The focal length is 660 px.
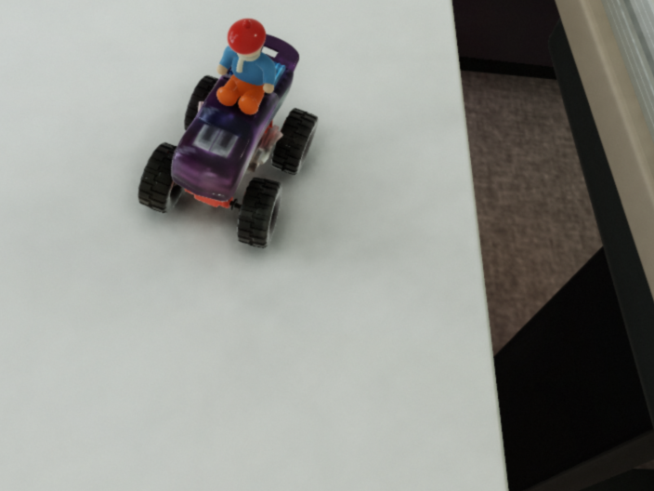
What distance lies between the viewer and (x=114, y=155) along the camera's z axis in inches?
10.98

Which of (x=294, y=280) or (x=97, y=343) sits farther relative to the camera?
(x=294, y=280)

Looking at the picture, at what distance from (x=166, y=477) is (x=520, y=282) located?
102.1 cm

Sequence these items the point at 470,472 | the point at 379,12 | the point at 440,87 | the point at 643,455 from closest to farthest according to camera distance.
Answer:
1. the point at 470,472
2. the point at 440,87
3. the point at 379,12
4. the point at 643,455

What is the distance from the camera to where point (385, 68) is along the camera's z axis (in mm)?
328

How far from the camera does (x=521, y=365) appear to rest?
58.6 centimetres

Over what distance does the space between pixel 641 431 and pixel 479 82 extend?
108.6 centimetres

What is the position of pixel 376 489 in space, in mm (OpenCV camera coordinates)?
(17, 83, 229)

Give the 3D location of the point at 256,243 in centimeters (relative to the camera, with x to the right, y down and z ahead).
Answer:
(-2.7, -0.1, 25.4)

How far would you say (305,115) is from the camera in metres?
0.271

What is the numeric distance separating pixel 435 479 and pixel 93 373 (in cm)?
12.6

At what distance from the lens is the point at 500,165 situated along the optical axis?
128.7 cm

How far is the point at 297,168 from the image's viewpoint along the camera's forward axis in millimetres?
274

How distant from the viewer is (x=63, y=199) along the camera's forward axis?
0.868 feet

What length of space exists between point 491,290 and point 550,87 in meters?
0.529

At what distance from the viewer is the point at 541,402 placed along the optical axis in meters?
0.546

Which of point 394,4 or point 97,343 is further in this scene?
point 394,4
